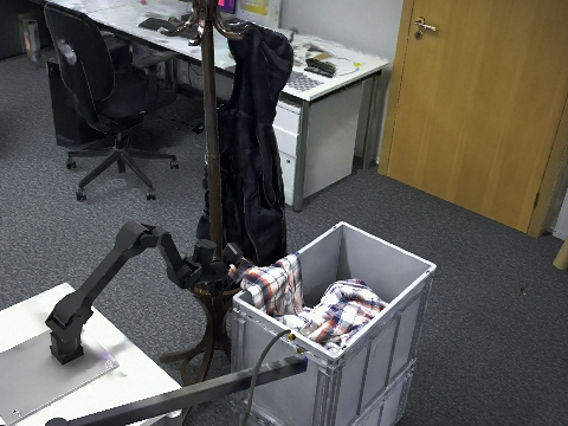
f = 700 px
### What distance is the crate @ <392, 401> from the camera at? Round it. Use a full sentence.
The distance from the camera to the crate @ <392, 401> is 2.6 m.

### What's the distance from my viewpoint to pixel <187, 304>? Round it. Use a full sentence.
By my estimate, pixel <187, 304> is 3.2 m from the camera.

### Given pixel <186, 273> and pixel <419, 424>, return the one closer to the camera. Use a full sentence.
Between pixel <186, 273> and pixel <419, 424>, the lens is nearest to pixel <186, 273>.

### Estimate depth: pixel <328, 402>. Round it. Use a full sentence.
The camera sees pixel <328, 402> at a depth of 2.0 m.

